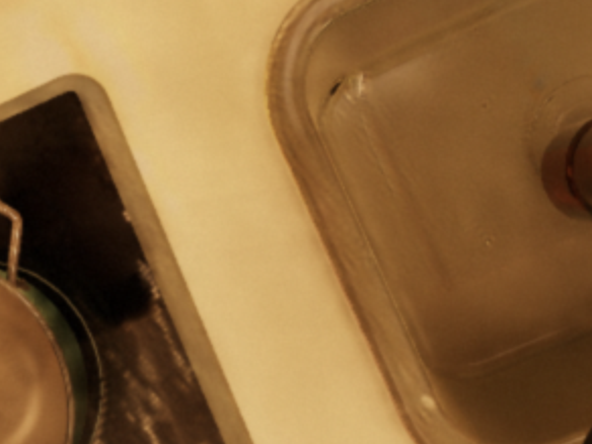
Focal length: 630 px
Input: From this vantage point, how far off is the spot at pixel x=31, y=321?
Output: about 22.1 centimeters
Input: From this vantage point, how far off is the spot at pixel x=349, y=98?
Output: about 27.9 centimeters
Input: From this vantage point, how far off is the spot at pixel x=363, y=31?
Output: about 23.6 centimeters
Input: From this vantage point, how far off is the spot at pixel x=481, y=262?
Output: about 27.7 centimeters
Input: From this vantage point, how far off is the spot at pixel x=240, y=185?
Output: about 22.1 centimeters
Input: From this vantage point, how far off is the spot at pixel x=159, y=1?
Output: about 22.2 centimeters
